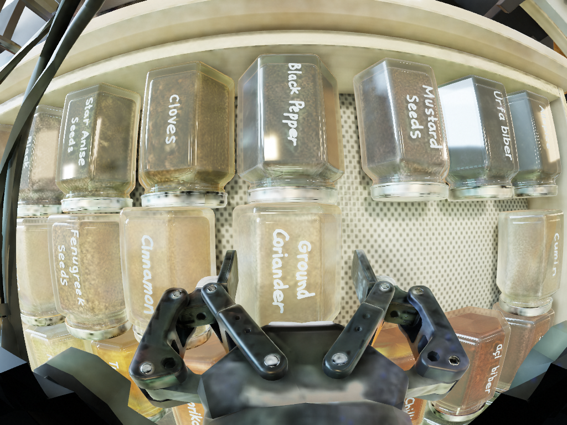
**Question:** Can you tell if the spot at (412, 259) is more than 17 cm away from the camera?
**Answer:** Yes.

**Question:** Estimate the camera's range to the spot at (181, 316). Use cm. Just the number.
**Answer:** 12.7

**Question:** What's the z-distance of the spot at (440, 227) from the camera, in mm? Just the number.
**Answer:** 223

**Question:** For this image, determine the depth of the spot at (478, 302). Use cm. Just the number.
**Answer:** 22.3

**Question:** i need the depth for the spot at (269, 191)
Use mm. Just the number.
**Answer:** 159

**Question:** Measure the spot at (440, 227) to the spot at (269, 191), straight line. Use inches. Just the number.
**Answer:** 6.7

